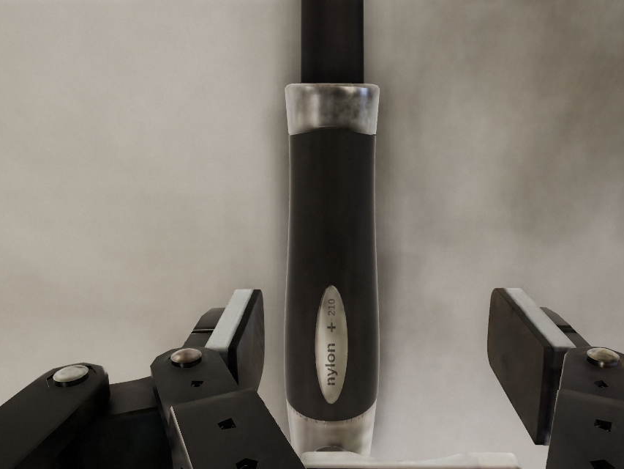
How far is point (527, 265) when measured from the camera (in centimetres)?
17.6

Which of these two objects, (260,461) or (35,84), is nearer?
(260,461)

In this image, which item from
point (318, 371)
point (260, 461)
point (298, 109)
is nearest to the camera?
point (260, 461)

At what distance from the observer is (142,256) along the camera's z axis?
17.6cm

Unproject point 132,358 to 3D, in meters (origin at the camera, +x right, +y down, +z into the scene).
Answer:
(-0.059, 0.041, 0.185)

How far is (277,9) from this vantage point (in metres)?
0.158

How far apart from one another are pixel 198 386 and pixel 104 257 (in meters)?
0.097

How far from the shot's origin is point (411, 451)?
7.60 inches

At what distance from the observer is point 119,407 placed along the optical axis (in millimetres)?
95

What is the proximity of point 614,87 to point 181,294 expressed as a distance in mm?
149

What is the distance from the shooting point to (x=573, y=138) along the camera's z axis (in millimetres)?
166

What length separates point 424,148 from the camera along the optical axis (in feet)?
0.550

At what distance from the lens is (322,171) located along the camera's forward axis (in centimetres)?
14.0

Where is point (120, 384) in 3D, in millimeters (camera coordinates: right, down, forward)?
(-35, 27, 103)

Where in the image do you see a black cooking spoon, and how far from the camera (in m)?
[340,221], 0.144 m

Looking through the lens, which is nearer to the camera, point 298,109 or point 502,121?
point 298,109

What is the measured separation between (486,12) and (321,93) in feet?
0.204

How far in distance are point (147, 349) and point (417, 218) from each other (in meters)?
0.098
